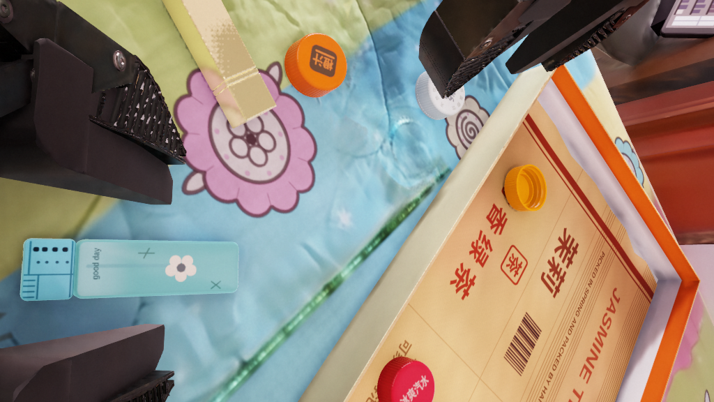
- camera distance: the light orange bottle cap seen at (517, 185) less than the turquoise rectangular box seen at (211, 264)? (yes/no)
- no
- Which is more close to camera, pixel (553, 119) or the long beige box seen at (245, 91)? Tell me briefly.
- I'd say the long beige box seen at (245, 91).
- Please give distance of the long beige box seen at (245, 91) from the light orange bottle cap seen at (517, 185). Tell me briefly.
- 20.1 centimetres or so.
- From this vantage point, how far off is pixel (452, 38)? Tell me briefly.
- 22.0 centimetres from the camera.
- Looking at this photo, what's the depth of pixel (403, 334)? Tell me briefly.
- Pixel (403, 334) sits about 29.0 centimetres away.
